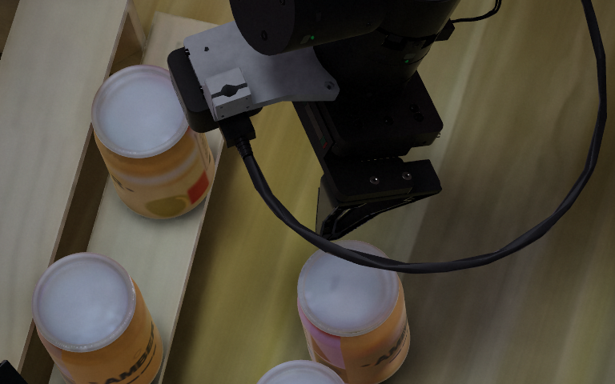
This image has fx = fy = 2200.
<question>In this picture, how far from the camera is the spot at (165, 315)?</question>
<answer>134 centimetres.</answer>
<question>Estimate depth: the orange jar near (173, 178).</question>
<answer>132 centimetres.</answer>
<question>what is distance of the spot at (21, 341) to the camera</question>
<answer>128 centimetres.</answer>
